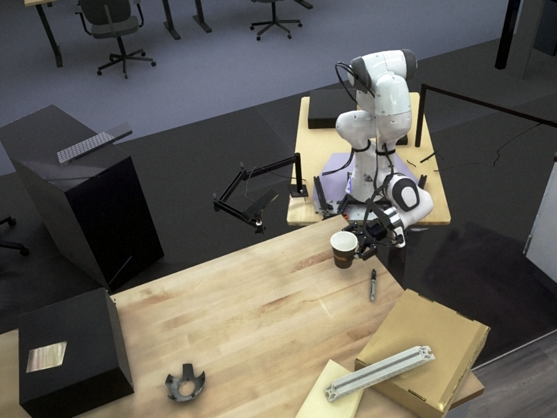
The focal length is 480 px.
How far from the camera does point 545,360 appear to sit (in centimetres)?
229.6

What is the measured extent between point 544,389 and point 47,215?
2739 mm

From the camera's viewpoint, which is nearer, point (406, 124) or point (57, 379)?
point (57, 379)

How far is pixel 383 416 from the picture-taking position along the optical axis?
1.273 meters

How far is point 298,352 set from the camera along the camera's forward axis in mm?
1441

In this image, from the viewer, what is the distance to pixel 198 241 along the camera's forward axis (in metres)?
3.129

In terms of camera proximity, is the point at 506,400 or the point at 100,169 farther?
the point at 100,169

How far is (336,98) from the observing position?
8.806 feet

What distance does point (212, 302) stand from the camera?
63.58 inches

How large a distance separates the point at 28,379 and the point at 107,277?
5.009 ft

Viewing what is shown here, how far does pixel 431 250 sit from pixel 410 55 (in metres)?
1.646

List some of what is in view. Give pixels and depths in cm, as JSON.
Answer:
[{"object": "small dark grey bracket", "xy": [187, 372], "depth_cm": 140.6}, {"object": "silver metal bar", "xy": [370, 373], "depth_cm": 125.5}, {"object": "cup", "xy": [343, 249], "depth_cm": 166.3}, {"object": "black equipment case", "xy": [63, 358], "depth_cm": 131.7}]

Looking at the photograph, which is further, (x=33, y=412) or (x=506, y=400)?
(x=506, y=400)

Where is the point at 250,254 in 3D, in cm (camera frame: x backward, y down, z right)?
(-177.1, 16.6, -10.3)

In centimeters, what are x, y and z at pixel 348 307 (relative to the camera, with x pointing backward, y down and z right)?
(-155.2, 31.5, 22.4)

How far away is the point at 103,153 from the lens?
8.526 feet

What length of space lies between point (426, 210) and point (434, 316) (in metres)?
0.370

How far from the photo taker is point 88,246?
102.51 inches
